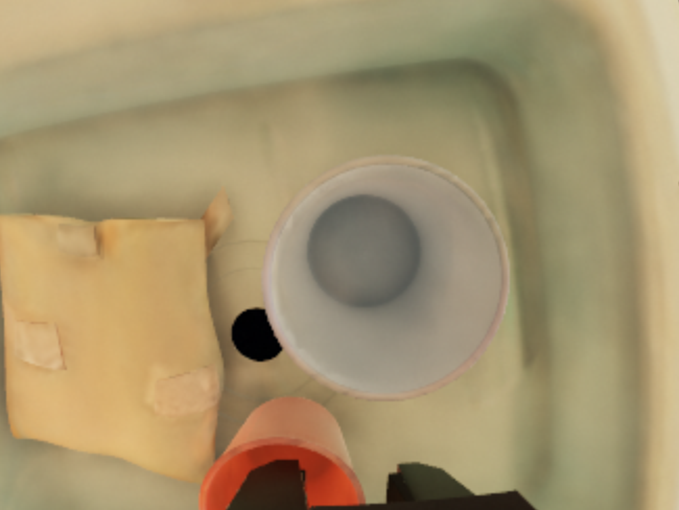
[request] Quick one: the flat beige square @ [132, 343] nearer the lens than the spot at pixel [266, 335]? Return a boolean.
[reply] True
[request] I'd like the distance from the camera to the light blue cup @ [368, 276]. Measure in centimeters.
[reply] 18.1 cm
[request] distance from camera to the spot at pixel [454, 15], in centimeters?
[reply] 13.7 cm
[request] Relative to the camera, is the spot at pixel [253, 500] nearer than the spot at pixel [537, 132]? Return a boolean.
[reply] True
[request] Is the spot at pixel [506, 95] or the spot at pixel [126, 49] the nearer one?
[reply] The spot at pixel [126, 49]
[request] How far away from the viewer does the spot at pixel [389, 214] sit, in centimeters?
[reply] 17.9 cm
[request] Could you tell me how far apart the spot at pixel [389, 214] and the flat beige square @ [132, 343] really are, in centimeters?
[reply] 8.7 cm
